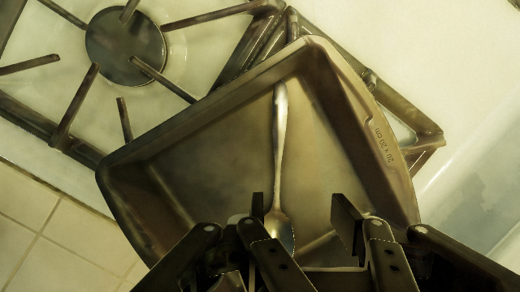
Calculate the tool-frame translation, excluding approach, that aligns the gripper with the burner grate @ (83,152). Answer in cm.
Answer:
Aligning the claw with the burner grate @ (83,152) in the end effector's frame takes 21.5 centimetres to the left and 1.1 centimetres up.
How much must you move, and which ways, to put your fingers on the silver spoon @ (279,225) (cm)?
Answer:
To touch the silver spoon @ (279,225), the robot must shift its gripper 0.3 centimetres to the left, 6.5 centimetres down and 8.2 centimetres forward.
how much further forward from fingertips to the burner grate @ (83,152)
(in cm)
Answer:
The burner grate @ (83,152) lies ahead of the gripper tips, along the gripper axis, by 10.7 centimetres.
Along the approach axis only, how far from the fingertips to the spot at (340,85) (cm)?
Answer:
Depth-wise, along the approach, the spot at (340,85) lies in front of the fingers by 4.2 centimetres.
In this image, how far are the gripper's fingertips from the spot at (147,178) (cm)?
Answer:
The spot at (147,178) lies roughly 15.4 centimetres from the fingertips.
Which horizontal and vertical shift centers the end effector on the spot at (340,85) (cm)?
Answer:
Lining the jaws up with the spot at (340,85) requires a translation of 3.8 centimetres to the right and 7.9 centimetres up.
